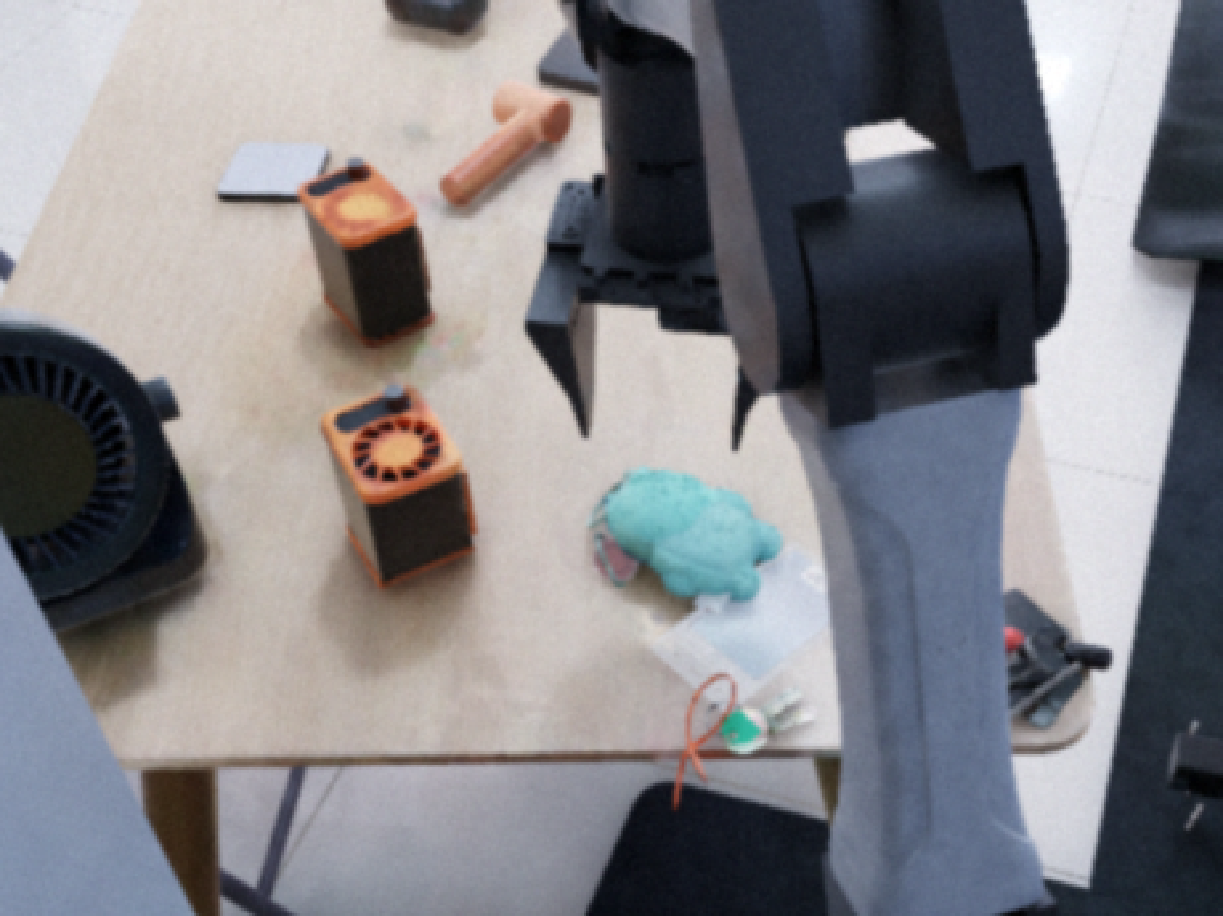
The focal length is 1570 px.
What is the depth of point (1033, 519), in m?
0.966
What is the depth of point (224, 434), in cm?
100.2
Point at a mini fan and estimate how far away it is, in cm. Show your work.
Pixel: (425, 519)
Opposite edges: (364, 398), (435, 565)
Size in pixels = √((435 - 364)² + (565 - 398)²) = 181 px
Real size ≈ 10.5 cm
Distance from the camera = focal length × real size / size in pixels = 1570 × 10.5 / 181 = 91.1 cm
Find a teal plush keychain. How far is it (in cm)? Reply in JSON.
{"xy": [693, 558], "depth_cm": 89.4}
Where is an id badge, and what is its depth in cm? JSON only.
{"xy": [754, 646], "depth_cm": 89.1}
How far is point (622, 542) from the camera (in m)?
0.910
